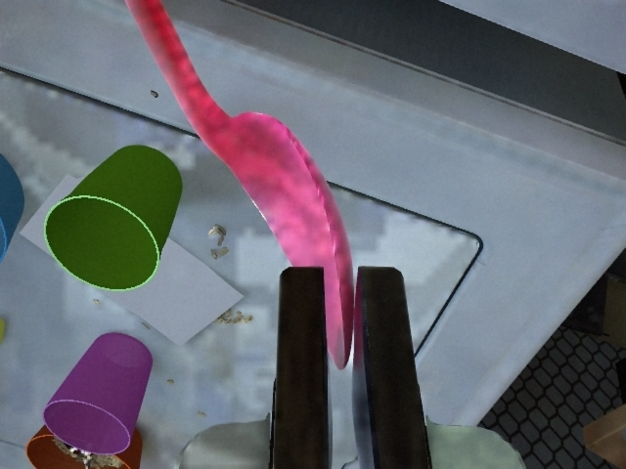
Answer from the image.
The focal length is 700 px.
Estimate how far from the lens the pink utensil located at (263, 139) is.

14.0 centimeters

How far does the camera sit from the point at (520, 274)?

51.8 centimeters

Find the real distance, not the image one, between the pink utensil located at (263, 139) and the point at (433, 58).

37.8 centimeters

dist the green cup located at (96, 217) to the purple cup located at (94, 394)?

15.9 centimeters

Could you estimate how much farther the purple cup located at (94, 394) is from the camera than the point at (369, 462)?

48.1 centimeters

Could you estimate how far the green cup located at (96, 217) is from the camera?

50.3 centimeters

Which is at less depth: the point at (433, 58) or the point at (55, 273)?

The point at (433, 58)

